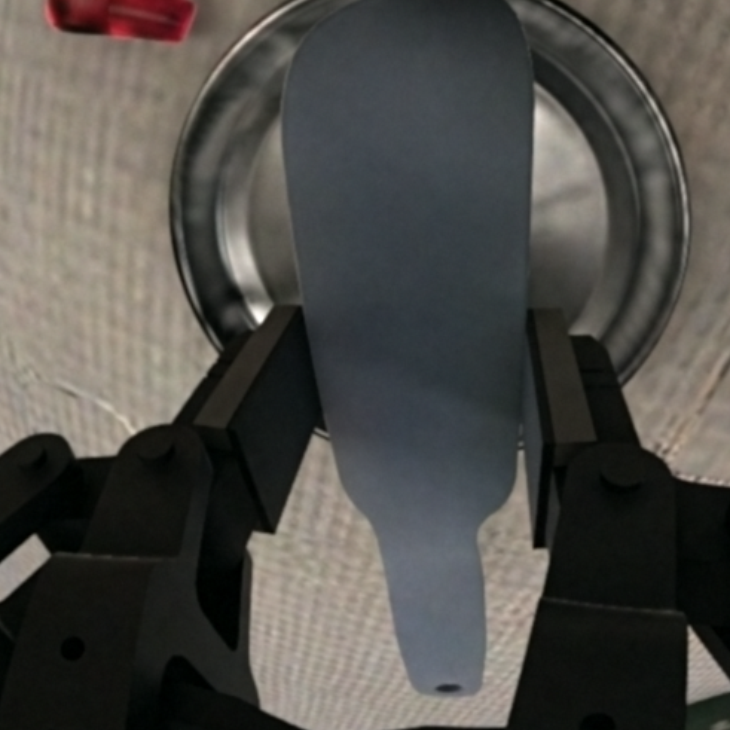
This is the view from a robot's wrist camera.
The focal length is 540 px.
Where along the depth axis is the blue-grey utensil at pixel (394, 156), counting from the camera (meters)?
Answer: 0.074 m
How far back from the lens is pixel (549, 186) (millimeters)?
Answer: 130 mm
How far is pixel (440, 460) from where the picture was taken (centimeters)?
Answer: 10.6 cm
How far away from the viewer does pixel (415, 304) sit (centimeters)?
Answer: 8.7 cm
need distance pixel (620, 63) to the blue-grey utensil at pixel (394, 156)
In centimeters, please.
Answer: 6.8 cm
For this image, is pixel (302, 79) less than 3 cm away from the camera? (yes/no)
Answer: No
